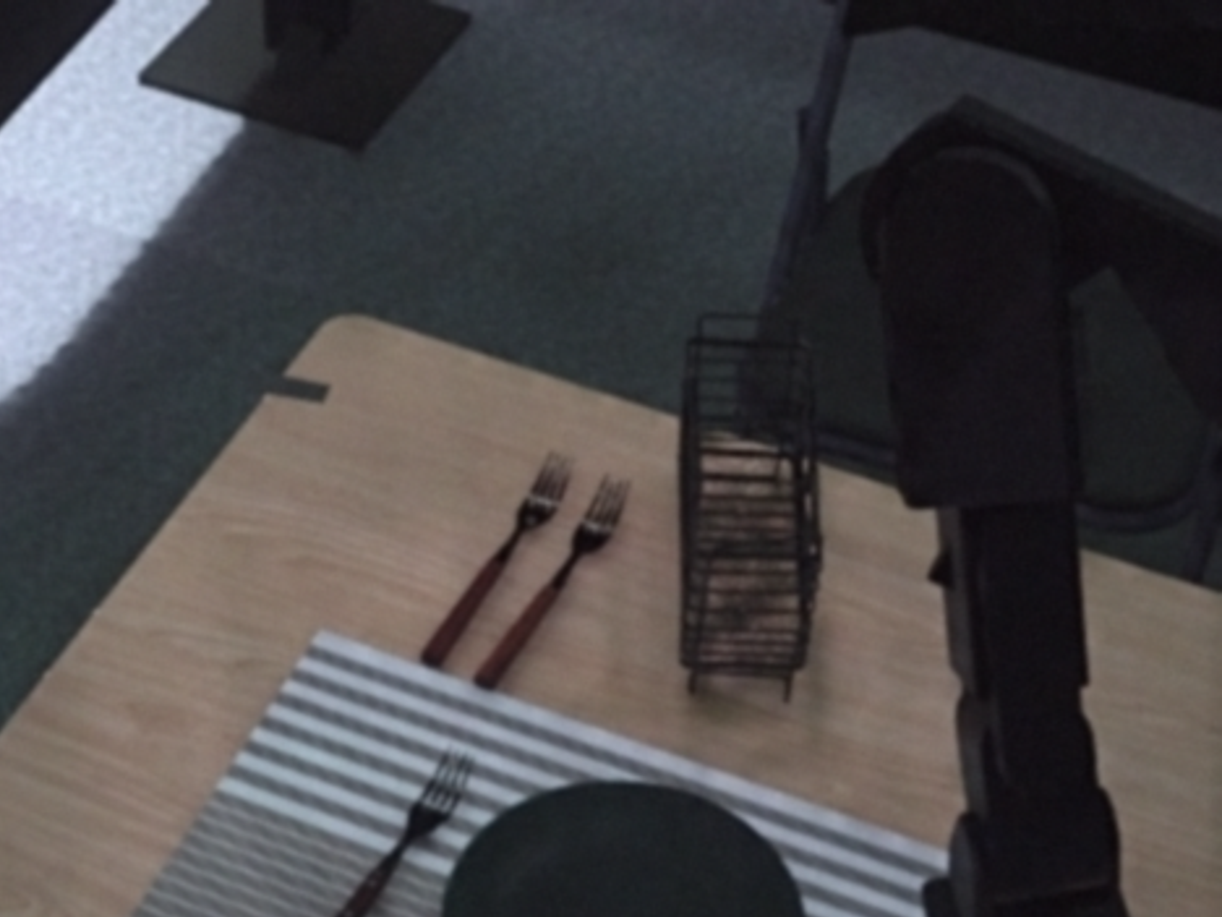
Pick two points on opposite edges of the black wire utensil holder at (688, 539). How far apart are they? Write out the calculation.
Actual span ≈ 9.0 cm
Opposite edges: (679, 509), (819, 507)
Apparent span = √((819 - 679)² + (509 - 507)²) = 140 px
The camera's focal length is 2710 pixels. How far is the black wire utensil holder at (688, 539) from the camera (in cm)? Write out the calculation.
Distance = focal length · actual span / apparent span = 2710 · 9.0 / 140 = 174.2 cm
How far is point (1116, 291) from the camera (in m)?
2.29
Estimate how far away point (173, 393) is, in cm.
285.9
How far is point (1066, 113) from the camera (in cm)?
321.2
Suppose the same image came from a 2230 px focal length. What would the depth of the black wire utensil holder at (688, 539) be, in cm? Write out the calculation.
Distance = focal length · actual span / apparent span = 2230 · 9.0 / 140 = 143.4 cm
